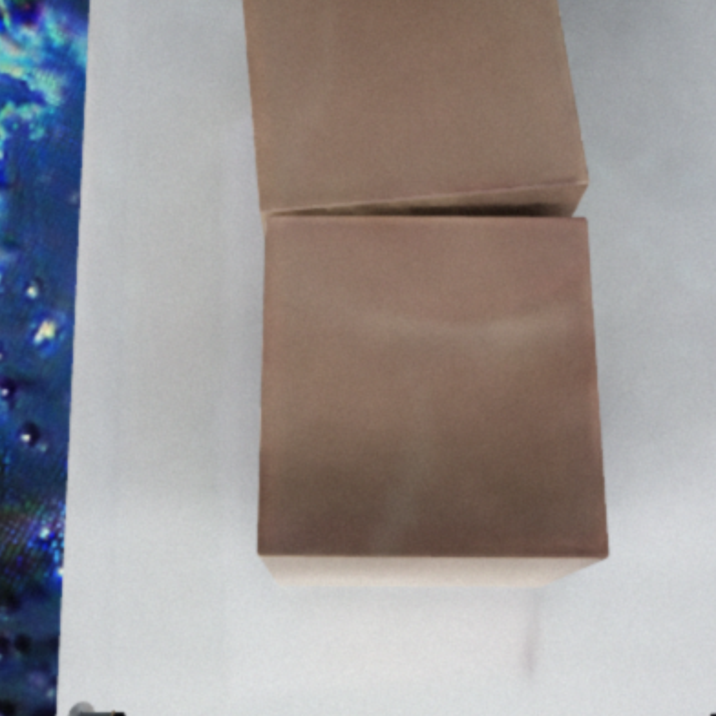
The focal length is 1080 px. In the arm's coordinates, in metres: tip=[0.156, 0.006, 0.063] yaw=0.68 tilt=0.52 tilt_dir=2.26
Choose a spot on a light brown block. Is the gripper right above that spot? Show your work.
Light brown block: pixel (431, 357)
Going straight down, the gripper lands at: (392, 698)
Error right in the picture ≈ 0.005 m
Error up in the picture ≈ 0.055 m
Picture right, in the arm's axes = (cos(yaw), sin(yaw)) = (cos(0.68), sin(0.68)) = (0.778, 0.629)
Picture up, in the arm's axes = (-sin(yaw), cos(yaw)) = (-0.629, 0.778)
Move = error right * picture right + error up * picture up = 0.005 * (0.778, 0.629) + 0.055 * (-0.629, 0.778) = (-0.031, 0.046) m
New position = tip + move = (0.156, 0.006) + (-0.031, 0.046) = (0.125, 0.052) m
Distance to move = sqrt((-0.031)^2 + 0.046^2) = 0.055 m
Lined up (within 0.02 m)? 0.055 >= 0.02, so no
